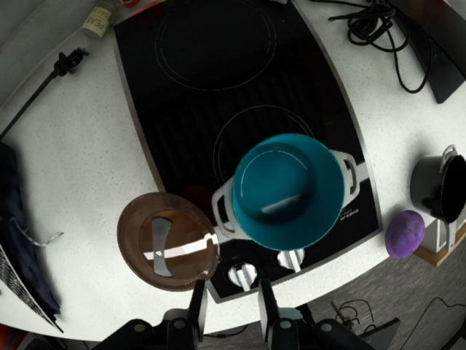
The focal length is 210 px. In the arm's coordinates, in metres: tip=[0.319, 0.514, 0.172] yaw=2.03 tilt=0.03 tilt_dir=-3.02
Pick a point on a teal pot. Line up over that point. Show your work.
Teal pot: pixel (283, 214)
Where the gripper would land: (231, 221)
Gap right in the picture ~ 0.069 m
Gap up in the picture ~ 0.008 m
Picture right, in the arm's axes = (cos(yaw), sin(yaw)) = (cos(2.03), sin(2.03)) = (-0.443, 0.896)
Picture up, in the arm's axes = (-sin(yaw), cos(yaw)) = (-0.896, -0.443)
Move = gap right * picture right + gap up * picture up = 0.069 * (-0.443, 0.896) + 0.008 * (-0.896, -0.443) = (-0.038, 0.058) m
Target = tip + move = (0.319, 0.514) + (-0.038, 0.058) = (0.281, 0.572) m
Distance to move = sqrt((-0.038)**2 + 0.058**2) = 0.069 m
Lined up to begin with (within 0.02 m)? 0.069 >= 0.02, so no
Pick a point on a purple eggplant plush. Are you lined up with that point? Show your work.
Purple eggplant plush: pixel (409, 228)
Where the gripper would land: (231, 221)
Gap right in the picture ~ 0.270 m
Gap up in the picture ~ -0.016 m
Picture right, in the arm's axes = (cos(yaw), sin(yaw)) = (cos(2.03), sin(2.03)) = (-0.443, 0.896)
Picture up, in the arm's axes = (-sin(yaw), cos(yaw)) = (-0.896, -0.443)
Move = gap right * picture right + gap up * picture up = 0.270 * (-0.443, 0.896) + (-0.016) * (-0.896, -0.443) = (-0.105, 0.249) m
Target = tip + move = (0.319, 0.514) + (-0.105, 0.249) = (0.214, 0.763) m
Distance to move = sqrt((-0.105)**2 + 0.249**2) = 0.270 m
Lined up (within 0.02 m)? 0.270 >= 0.02, so no
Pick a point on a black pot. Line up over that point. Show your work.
Black pot: pixel (438, 179)
Where the gripper would land: (231, 221)
Gap right in the picture ~ 0.312 m
Gap up in the picture ~ 0.060 m
Picture right, in the arm's axes = (cos(yaw), sin(yaw)) = (cos(2.03), sin(2.03)) = (-0.443, 0.896)
Picture up, in the arm's axes = (-sin(yaw), cos(yaw)) = (-0.896, -0.443)
Move = gap right * picture right + gap up * picture up = 0.312 * (-0.443, 0.896) + 0.060 * (-0.896, -0.443) = (-0.192, 0.253) m
Target = tip + move = (0.319, 0.514) + (-0.192, 0.253) = (0.127, 0.767) m
Distance to move = sqrt((-0.192)**2 + 0.253**2) = 0.318 m
Lined up to begin with (within 0.02 m)? 0.318 >= 0.02, so no
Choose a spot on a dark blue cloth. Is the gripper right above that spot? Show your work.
Dark blue cloth: pixel (28, 263)
Where the gripper would land: (231, 221)
Gap right in the picture ~ -0.392 m
Gap up in the picture ~ -0.103 m
Picture right, in the arm's axes = (cos(yaw), sin(yaw)) = (cos(2.03), sin(2.03)) = (-0.443, 0.896)
Picture up, in the arm's axes = (-sin(yaw), cos(yaw)) = (-0.896, -0.443)
Move = gap right * picture right + gap up * picture up = -0.392 * (-0.443, 0.896) + (-0.103) * (-0.896, -0.443) = (0.266, -0.306) m
Target = tip + move = (0.319, 0.514) + (0.266, -0.306) = (0.585, 0.208) m
Distance to move = sqrt(0.266**2 + (-0.306)**2) = 0.405 m
Lined up (within 0.02 m)? 0.405 >= 0.02, so no
